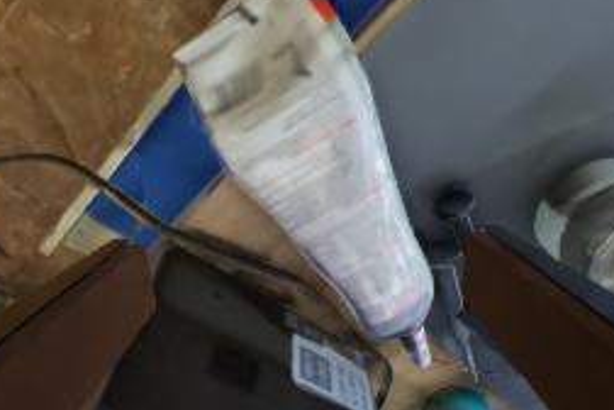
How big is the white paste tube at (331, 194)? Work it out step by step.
True size ≈ 14.8 cm
Edge pixels: (237, 5), (402, 336)
Size in pixels = √((402 - 237)² + (336 - 5)²) = 370 px
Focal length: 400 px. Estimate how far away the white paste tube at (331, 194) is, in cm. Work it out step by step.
Distance = focal length · true size / size in pixels = 400 · 14.8 / 370 = 16.0 cm
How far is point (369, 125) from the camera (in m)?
0.15
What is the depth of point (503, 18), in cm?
13.8
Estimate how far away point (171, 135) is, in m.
0.24
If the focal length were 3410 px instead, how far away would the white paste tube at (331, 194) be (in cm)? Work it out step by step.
Distance = focal length · true size / size in pixels = 3410 · 14.8 / 370 = 136.4 cm
